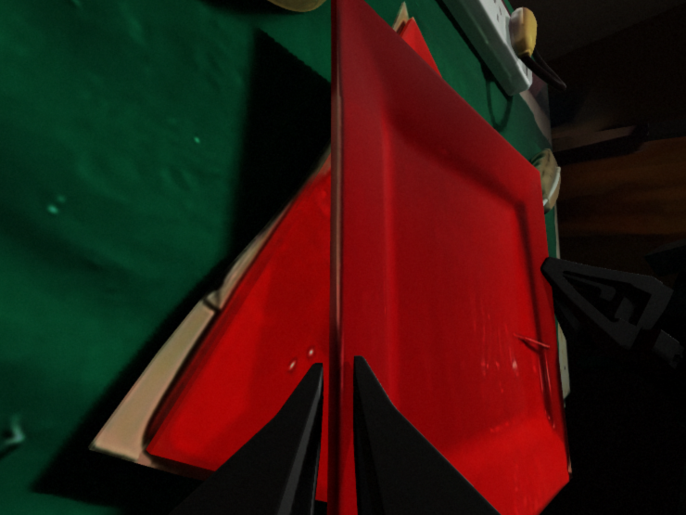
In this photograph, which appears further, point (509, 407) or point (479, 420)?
point (509, 407)

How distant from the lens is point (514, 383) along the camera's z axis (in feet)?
0.75

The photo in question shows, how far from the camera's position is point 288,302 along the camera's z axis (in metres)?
0.13

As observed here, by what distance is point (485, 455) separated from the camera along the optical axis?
0.18 meters

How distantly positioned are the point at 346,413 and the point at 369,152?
0.327 ft

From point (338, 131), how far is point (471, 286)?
133mm

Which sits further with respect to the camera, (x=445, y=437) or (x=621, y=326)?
(x=621, y=326)

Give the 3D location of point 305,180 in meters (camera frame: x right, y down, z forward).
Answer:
(-0.016, -0.032, 0.139)

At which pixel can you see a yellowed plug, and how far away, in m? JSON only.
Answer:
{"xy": [520, 18], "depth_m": 0.312}

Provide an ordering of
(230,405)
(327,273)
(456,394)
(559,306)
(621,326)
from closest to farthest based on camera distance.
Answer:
(230,405) → (327,273) → (456,394) → (621,326) → (559,306)

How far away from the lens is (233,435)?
10.6 cm

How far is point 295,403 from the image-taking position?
0.267ft

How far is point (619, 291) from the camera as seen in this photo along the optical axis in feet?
0.87

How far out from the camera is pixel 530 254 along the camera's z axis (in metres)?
0.27

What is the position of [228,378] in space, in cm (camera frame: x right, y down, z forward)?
(-3.6, 3.8, 10.6)

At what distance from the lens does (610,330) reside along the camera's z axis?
0.24m

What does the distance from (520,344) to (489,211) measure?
10.1 centimetres

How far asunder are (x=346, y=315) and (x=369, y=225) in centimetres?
3.9
